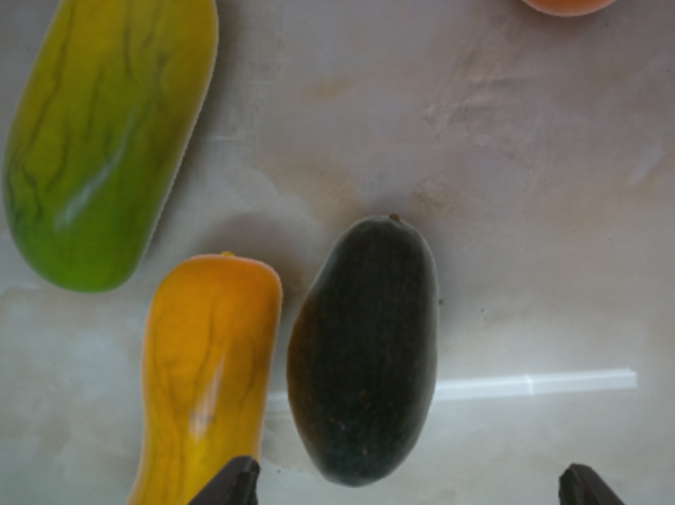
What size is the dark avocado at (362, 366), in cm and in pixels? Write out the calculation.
True size ≈ 8.6 cm
Edge pixels: (362, 219), (362, 487)
Size in pixels = 487 - 219 = 268 px
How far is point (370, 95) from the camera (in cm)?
17.3
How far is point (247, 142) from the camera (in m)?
0.18
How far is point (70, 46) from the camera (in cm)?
13.6
